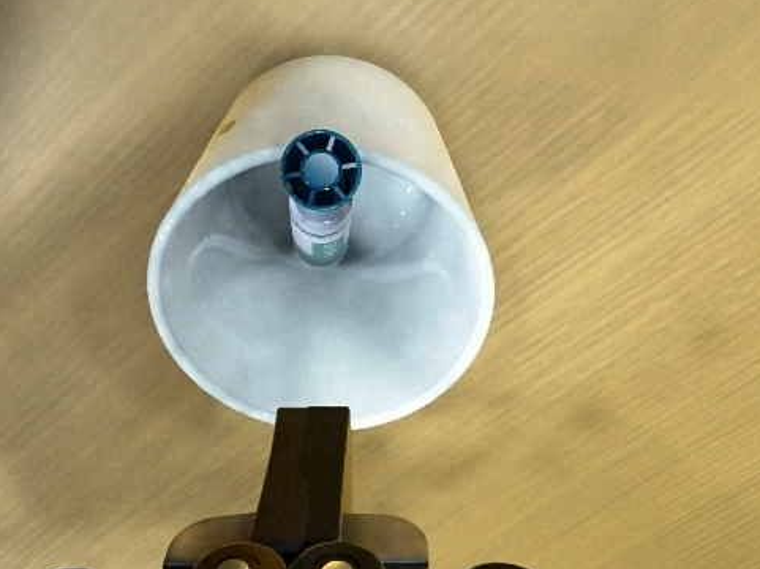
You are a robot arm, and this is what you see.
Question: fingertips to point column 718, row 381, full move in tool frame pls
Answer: Right 14.4 centimetres; down 11.2 centimetres; forward 22.2 centimetres

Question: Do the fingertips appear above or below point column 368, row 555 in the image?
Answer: Above

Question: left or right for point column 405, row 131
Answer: Right

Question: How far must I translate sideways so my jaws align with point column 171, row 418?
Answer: Left 8.1 centimetres

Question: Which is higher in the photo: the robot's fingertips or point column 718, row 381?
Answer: Point column 718, row 381

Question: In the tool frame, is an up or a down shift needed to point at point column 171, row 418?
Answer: Down

